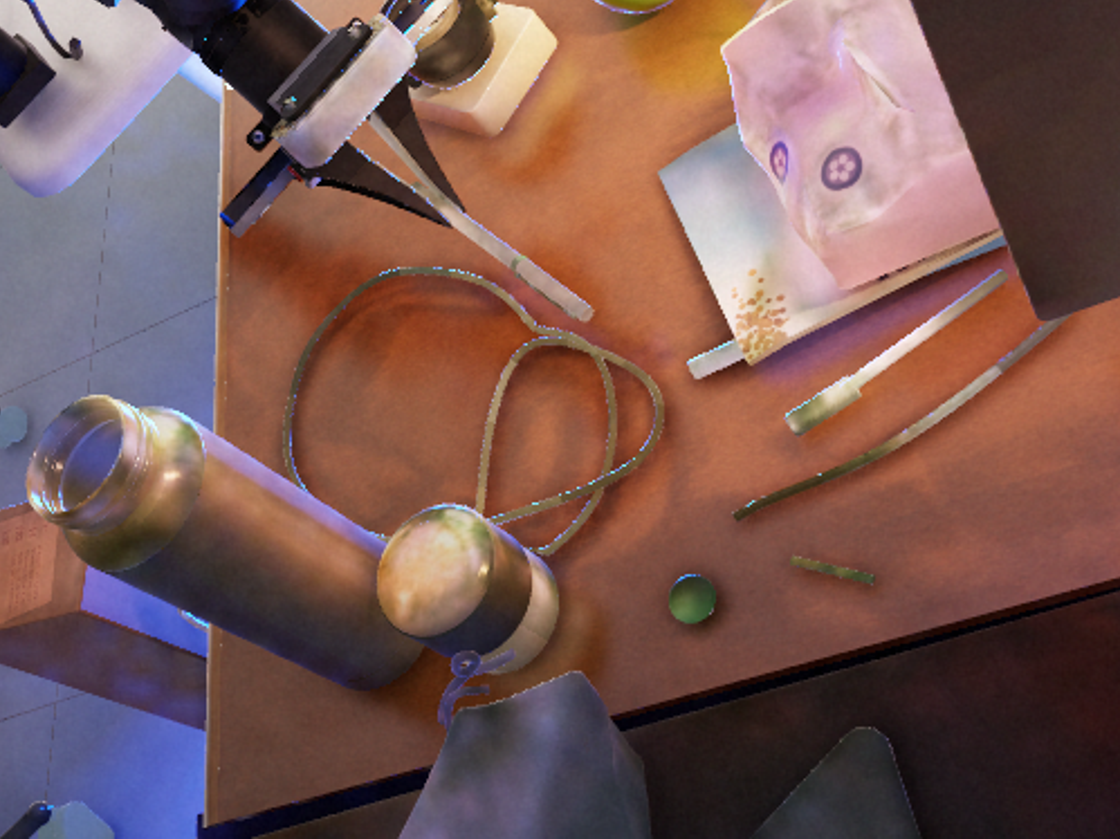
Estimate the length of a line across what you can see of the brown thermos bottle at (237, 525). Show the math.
Actual span ≈ 6.9 cm
Edges: (195, 616), (266, 467)
Span in pixels = √((266 − 195)² + (616 − 467)²) = 165 px
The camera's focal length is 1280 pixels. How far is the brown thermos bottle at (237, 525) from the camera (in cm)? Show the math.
Depth = focal length × actual span ÷ span in pixels = 1280 × 6.9 ÷ 165 = 53.5 cm
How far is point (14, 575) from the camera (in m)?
0.773
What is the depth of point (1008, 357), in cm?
54.0
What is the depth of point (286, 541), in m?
0.548
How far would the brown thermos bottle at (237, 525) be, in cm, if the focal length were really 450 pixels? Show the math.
Depth = focal length × actual span ÷ span in pixels = 450 × 6.9 ÷ 165 = 18.8 cm
